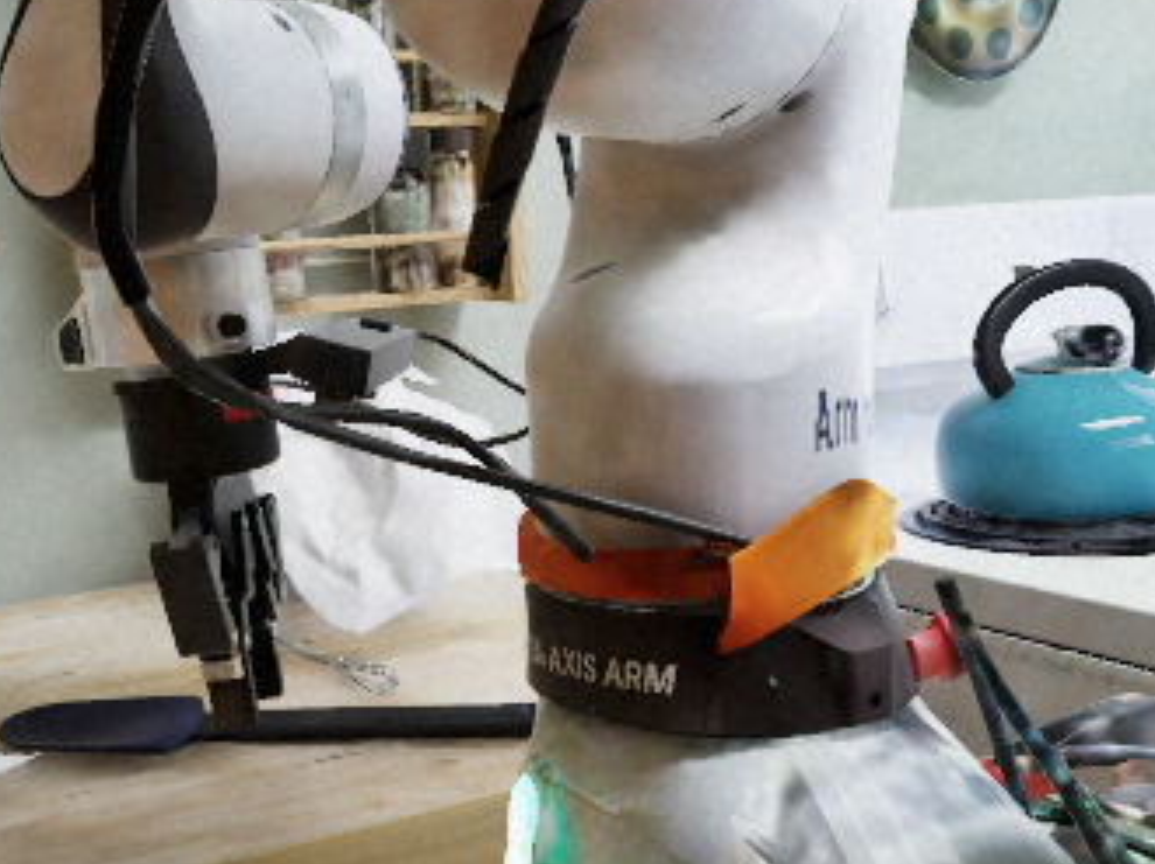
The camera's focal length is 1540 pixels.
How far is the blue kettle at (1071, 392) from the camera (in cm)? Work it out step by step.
True size ≈ 20.4 cm
Edges: (1071, 259), (1071, 520)
Apparent size = 520 - 259 = 261 px
Depth = focal length · true size / apparent size = 1540 · 20.4 / 261 = 120.4 cm
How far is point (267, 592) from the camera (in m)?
0.791
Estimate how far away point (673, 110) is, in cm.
41.7
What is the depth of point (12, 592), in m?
1.127
